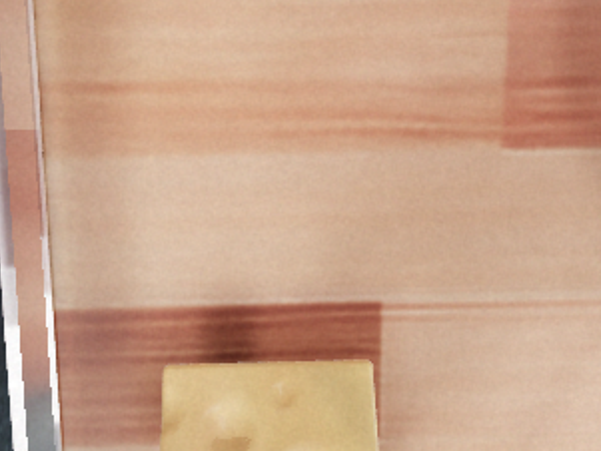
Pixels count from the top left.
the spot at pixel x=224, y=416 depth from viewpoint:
0.143 metres
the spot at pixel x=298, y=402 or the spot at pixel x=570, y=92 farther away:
the spot at pixel x=570, y=92
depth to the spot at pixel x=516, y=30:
0.168 metres
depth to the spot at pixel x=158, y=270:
0.167 metres
